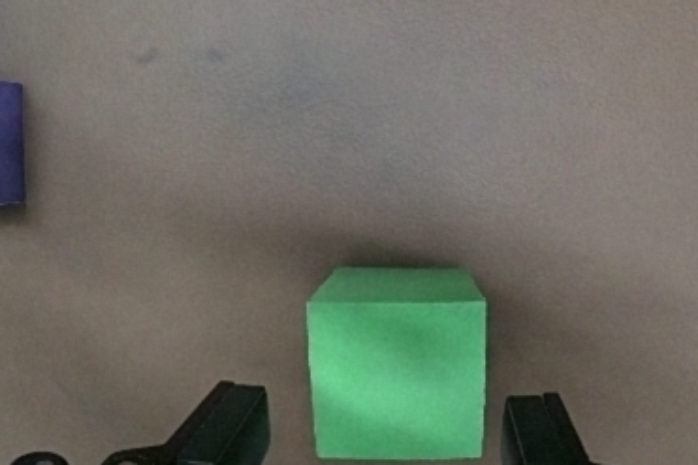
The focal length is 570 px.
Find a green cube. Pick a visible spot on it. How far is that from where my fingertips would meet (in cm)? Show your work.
Where the fingertips would meet: at (387, 406), depth ~ 16.7 cm
Green cube: at (373, 337), depth ~ 18.5 cm
Forward = object depth - fingertip depth = 18.5 - 16.7 = 1.8 cm
Right of the fingertips ~ -0.5 cm
Down from the fingertips ~ -1.8 cm
Total distance = sqrt(forward**2 + right**2 + down**2) = sqrt(1.8**2 + (-0.5)**2 + (-1.8)**2) = 2.6 cm
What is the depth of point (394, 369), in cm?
18.6
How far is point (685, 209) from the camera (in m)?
0.242
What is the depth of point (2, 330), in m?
0.251
